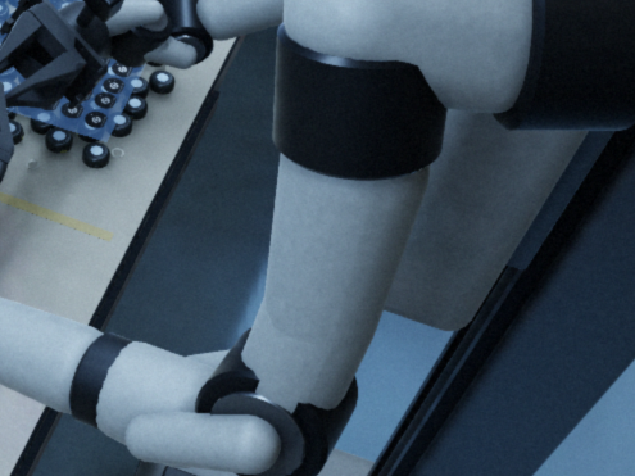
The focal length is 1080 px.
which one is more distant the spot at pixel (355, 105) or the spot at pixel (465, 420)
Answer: spot at pixel (465, 420)
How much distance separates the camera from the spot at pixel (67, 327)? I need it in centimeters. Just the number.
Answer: 71.3
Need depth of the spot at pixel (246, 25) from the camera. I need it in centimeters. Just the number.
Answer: 109.1
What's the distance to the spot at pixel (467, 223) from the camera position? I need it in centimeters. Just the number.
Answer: 76.4
